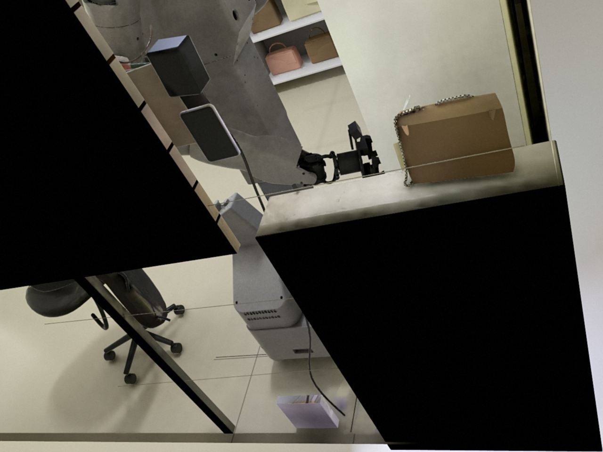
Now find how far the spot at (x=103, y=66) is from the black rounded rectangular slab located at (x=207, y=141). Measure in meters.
about 0.23 metres
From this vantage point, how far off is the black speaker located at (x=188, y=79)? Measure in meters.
about 1.00 metres
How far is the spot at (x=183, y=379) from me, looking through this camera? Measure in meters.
about 1.84 metres
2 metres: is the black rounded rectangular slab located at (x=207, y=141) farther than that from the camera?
no
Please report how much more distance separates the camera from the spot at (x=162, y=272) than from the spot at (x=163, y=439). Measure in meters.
about 0.82 metres
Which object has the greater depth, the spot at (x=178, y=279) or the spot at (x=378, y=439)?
the spot at (x=178, y=279)
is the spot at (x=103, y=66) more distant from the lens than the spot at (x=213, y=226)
no
